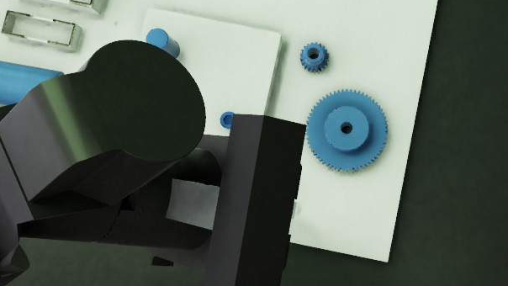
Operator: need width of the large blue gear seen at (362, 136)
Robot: 6.0 cm.
